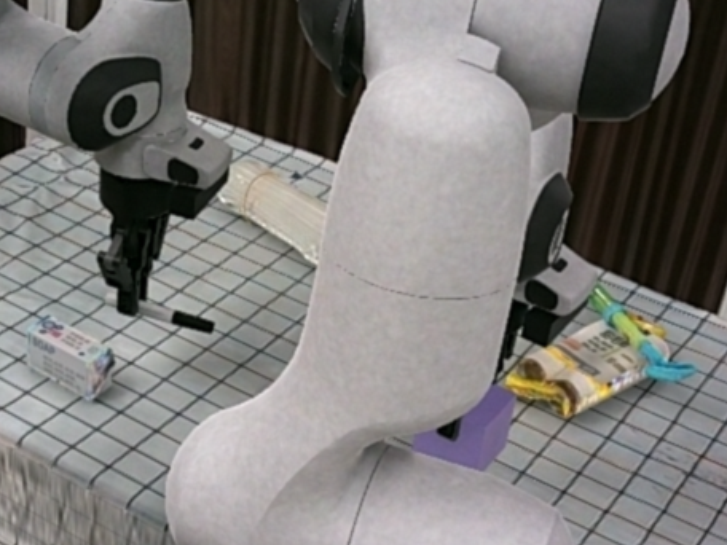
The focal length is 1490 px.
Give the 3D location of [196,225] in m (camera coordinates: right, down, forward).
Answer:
(-0.208, -0.059, 1.858)

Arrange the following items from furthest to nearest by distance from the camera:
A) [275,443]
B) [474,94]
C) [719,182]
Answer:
[719,182], [275,443], [474,94]

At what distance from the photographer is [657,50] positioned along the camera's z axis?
2.600ft

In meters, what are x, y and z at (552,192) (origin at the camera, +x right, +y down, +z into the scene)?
(0.150, -0.064, 1.193)

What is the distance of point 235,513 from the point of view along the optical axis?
87.4 centimetres

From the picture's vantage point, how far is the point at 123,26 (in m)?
1.31

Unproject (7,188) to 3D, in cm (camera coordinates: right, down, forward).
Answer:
(-45.2, -10.6, 187.6)

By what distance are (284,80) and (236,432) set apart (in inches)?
48.40

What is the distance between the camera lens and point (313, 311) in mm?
830

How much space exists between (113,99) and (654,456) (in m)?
0.69

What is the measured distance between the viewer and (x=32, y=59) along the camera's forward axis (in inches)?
50.68

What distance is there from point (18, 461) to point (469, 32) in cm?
83.2

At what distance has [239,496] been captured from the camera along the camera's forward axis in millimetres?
871

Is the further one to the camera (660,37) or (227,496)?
(227,496)

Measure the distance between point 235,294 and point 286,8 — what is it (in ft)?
1.54

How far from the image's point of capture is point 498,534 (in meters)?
0.86

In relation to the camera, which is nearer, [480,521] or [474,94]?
[474,94]

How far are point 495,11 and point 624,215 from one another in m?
1.14

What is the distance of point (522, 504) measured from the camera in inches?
34.54

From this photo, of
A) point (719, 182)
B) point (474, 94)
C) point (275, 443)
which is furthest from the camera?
point (719, 182)

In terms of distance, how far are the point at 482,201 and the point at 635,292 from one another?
112.5 centimetres

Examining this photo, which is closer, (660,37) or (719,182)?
(660,37)

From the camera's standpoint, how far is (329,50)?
0.83m
